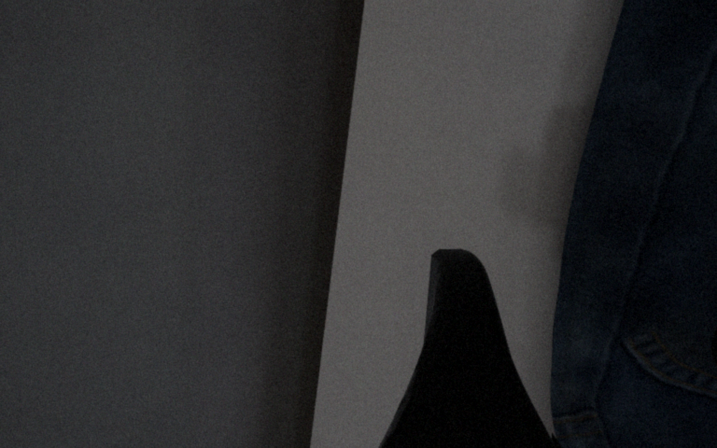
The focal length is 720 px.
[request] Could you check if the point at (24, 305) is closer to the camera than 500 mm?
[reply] yes
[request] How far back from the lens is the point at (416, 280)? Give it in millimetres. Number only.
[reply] 254
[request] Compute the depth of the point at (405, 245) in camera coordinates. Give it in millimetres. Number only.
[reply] 252
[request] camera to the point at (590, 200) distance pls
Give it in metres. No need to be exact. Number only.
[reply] 0.19
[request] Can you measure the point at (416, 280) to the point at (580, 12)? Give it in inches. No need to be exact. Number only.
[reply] 4
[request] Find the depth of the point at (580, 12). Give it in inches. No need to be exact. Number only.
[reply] 8
